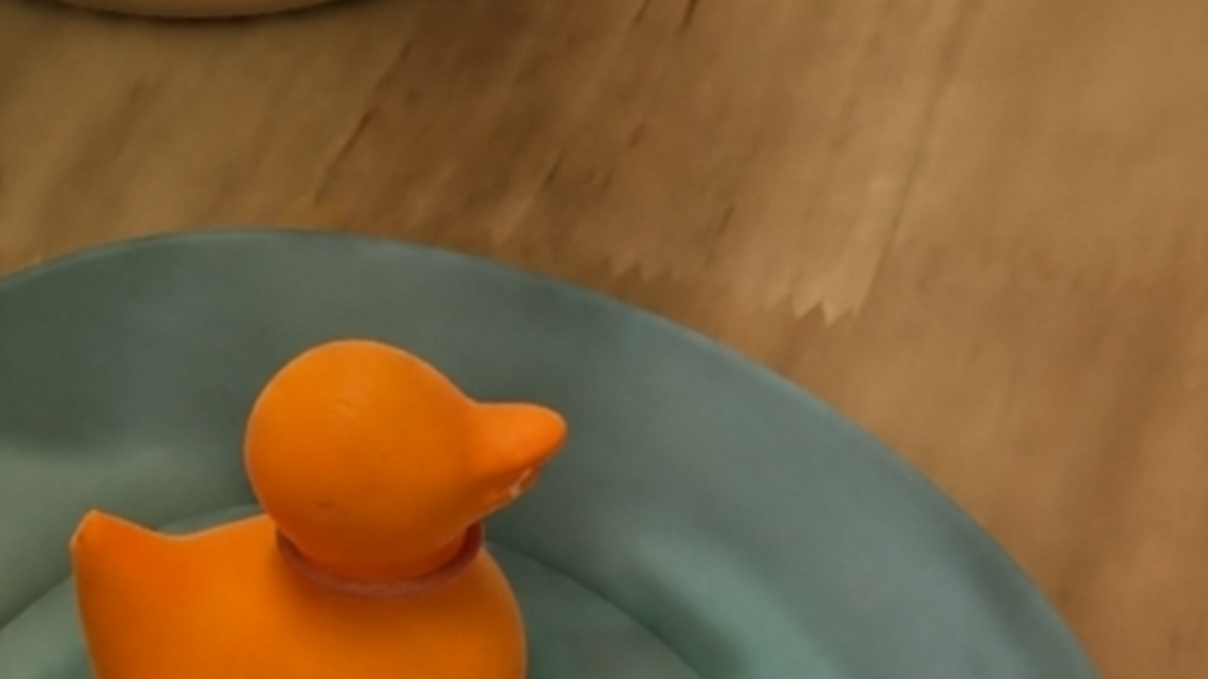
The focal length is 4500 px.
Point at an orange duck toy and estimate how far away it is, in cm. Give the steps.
Position in the image: (383, 554)
Endpoints: (72, 536), (518, 610)
Span in the image = sqrt((518 - 72)^2 + (610 - 536)^2) = 452 px
Physical span: about 4.9 cm
Depth = focal length * physical span / span in the image = 4500 * 4.9 / 452 = 48.8 cm
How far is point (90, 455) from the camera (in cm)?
52.0
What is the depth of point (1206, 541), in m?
0.538
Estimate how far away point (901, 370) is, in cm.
55.9
